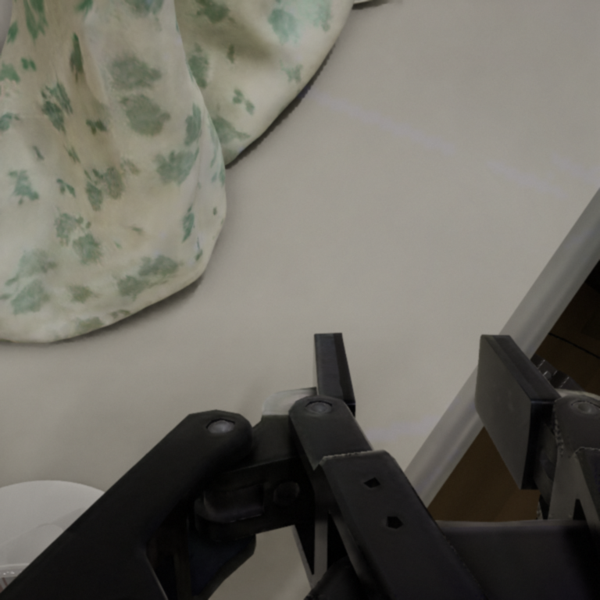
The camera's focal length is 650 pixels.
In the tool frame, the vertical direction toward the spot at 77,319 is down.
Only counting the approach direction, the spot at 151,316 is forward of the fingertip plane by 0.096 m.
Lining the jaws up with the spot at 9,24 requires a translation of 0.130 m to the left and 0.088 m up.
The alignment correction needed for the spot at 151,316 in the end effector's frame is 0.088 m to the left and 0.023 m down.
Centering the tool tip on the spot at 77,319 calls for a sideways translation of 0.113 m to the left.
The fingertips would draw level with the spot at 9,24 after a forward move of 0.095 m.
